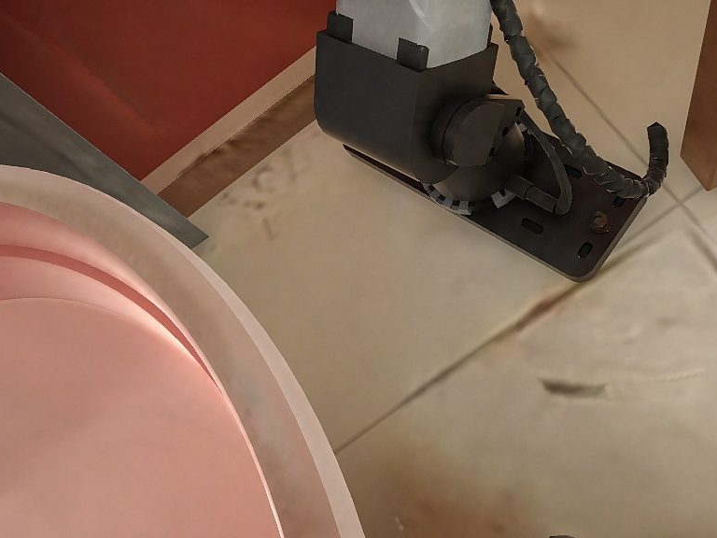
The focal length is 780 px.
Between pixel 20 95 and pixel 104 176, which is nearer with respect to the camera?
pixel 20 95

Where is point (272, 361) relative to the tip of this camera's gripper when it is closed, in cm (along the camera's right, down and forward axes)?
(-1.0, -2.2, 3.7)

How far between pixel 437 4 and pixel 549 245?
0.563 feet

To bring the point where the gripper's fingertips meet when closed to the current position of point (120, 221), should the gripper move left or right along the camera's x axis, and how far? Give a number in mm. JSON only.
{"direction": "left", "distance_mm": 44}

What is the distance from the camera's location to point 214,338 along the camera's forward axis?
13.7 centimetres

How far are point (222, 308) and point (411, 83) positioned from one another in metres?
0.239

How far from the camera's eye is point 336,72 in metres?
0.386

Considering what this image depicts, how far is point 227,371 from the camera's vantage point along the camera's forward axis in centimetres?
13.4

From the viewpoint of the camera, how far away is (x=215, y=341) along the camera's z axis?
5.40 inches

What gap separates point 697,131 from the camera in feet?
1.323

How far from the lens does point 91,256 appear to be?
17.0cm

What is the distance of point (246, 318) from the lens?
140 millimetres

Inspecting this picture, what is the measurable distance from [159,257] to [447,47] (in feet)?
0.796

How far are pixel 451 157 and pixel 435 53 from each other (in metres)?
0.051

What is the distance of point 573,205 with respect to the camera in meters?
0.460

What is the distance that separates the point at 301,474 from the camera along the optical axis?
122 millimetres

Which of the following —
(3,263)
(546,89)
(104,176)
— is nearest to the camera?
(3,263)

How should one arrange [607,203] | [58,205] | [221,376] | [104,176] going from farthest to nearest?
1. [104,176]
2. [607,203]
3. [58,205]
4. [221,376]

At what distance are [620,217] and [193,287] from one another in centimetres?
35.3

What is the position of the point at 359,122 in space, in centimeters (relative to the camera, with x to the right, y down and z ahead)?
(0.1, -7.3, 38.8)

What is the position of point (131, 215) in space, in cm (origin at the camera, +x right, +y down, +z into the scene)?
(-4.6, -1.1, 15.7)

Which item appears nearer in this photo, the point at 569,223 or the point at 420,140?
the point at 420,140

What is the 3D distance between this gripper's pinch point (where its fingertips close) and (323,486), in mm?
24

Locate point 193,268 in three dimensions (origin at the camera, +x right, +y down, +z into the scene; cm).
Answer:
(-3.1, 0.0, 14.6)

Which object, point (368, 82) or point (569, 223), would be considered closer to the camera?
point (368, 82)

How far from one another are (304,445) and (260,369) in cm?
1.6
